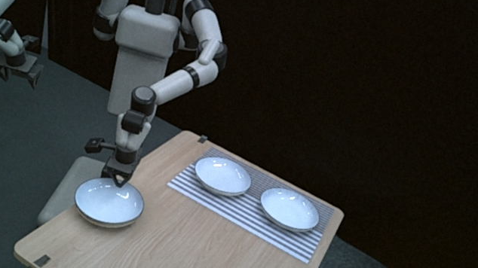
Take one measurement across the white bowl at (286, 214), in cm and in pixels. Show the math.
Physical size ≈ 18.0 cm
Edge pixels: (261, 195), (317, 224)
Size in the image = √((317 - 261)² + (224 - 195)²) = 63 px
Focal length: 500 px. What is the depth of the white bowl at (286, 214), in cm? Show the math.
Depth = focal length × physical size / size in the image = 500 × 18.0 / 63 = 142.9 cm
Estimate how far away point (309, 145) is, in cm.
262.4
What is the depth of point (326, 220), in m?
1.50
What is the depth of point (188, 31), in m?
1.66
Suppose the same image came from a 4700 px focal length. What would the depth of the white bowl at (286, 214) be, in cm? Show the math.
Depth = focal length × physical size / size in the image = 4700 × 18.0 / 63 = 1342.9 cm
